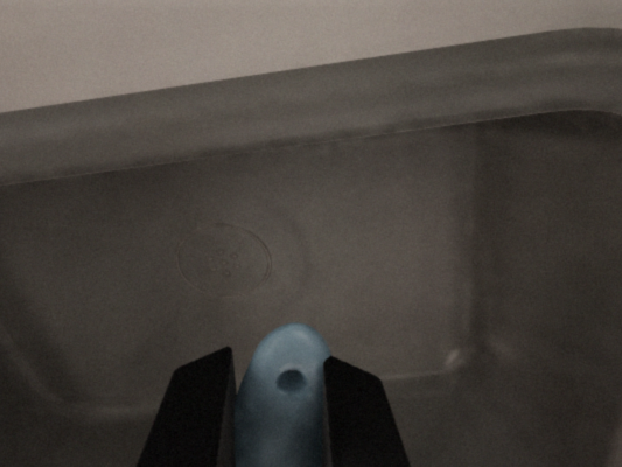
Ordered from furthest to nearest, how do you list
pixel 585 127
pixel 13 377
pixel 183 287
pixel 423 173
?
1. pixel 13 377
2. pixel 183 287
3. pixel 423 173
4. pixel 585 127

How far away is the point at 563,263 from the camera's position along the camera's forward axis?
0.158 meters

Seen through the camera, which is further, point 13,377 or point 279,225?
point 13,377

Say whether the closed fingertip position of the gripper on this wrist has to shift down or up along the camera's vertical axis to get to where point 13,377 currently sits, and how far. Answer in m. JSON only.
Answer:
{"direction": "down", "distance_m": 0.029}

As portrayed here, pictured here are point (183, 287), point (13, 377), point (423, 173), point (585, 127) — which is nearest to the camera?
point (585, 127)

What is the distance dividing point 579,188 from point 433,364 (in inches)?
4.59

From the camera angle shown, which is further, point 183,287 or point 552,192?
point 183,287

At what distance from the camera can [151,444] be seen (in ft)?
0.269

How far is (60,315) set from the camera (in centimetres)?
21.9

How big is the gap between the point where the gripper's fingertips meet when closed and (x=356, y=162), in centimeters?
9.2

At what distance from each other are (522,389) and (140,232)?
0.145 meters

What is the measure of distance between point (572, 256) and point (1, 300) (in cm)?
19.7

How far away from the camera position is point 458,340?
228 millimetres

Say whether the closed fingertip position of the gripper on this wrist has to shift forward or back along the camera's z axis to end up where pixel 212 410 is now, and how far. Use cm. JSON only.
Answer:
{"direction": "back", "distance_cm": 1.8}

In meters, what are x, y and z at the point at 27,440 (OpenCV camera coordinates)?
(-0.120, 0.087, 0.239)

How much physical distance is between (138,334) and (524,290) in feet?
0.473

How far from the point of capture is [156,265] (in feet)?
0.668

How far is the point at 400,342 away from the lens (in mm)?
229

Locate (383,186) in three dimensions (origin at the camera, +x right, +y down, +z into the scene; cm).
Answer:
(2.3, -1.5, 18.4)

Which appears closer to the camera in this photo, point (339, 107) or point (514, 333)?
point (339, 107)

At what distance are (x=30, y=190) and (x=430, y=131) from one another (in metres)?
0.128

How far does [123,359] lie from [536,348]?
0.519 ft

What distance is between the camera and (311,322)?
22.2cm

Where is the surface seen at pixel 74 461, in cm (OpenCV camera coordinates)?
(-9.9, 9.6, 23.8)

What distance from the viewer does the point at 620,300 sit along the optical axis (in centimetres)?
14.1

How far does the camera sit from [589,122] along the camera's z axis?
0.423 ft

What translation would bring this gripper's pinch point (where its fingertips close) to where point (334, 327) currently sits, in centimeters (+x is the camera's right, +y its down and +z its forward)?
(1.5, 0.6, 11.8)
